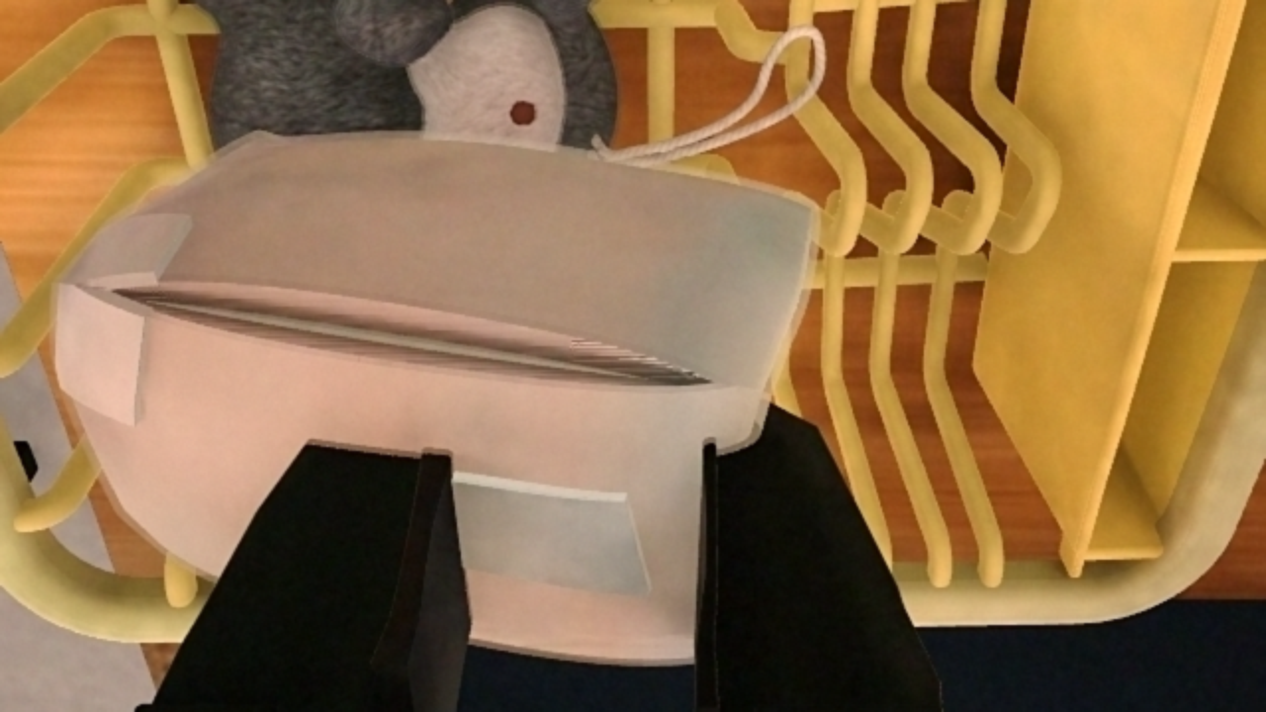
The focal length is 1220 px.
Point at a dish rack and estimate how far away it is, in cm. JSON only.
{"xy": [1079, 335], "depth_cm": 17.5}
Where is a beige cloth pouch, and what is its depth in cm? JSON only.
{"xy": [602, 412], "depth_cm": 10.7}
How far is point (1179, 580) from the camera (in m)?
0.186
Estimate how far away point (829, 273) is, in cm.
19.8
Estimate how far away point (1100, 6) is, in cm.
15.7
